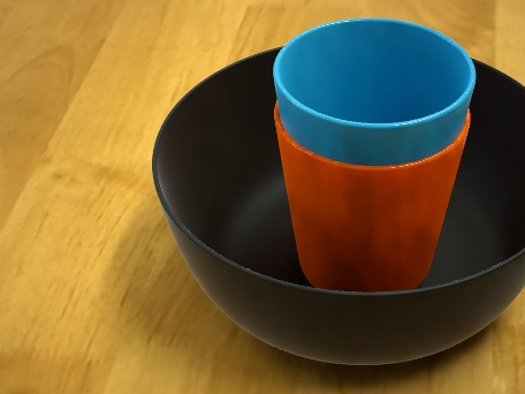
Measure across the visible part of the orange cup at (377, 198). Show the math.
Physical size ≈ 6.4 cm
Edge pixels: (288, 195), (448, 202)
Size in the image = √((448 − 288)² + (202 − 195)²) = 160 px
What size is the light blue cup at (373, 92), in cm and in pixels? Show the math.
Physical size ≈ 7.2 cm
Edge pixels: (276, 92), (473, 92)
Size in the image = 473 − 276 = 197 px
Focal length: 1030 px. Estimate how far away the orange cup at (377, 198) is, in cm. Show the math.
Distance from the camera = focal length × physical size / size in the image = 1030 × 6.4 / 160 = 41.2 cm
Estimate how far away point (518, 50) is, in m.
0.599
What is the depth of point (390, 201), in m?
0.388
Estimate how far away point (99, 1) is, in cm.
65.0
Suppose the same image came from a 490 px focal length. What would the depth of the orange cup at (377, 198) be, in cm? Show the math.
Distance from the camera = focal length × physical size / size in the image = 490 × 6.4 / 160 = 19.6 cm
